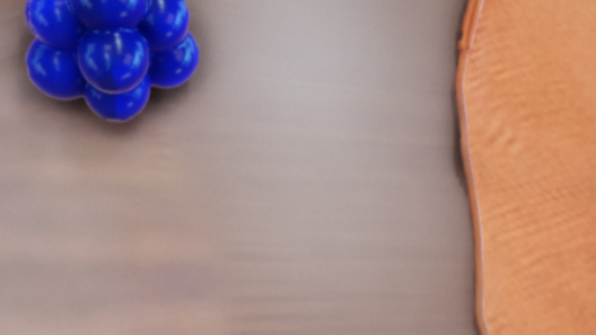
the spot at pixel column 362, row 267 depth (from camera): 181 mm.
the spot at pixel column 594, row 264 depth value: 196 mm.
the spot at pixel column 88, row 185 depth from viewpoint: 169 mm.
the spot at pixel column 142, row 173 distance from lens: 174 mm.
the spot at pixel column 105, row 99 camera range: 162 mm.
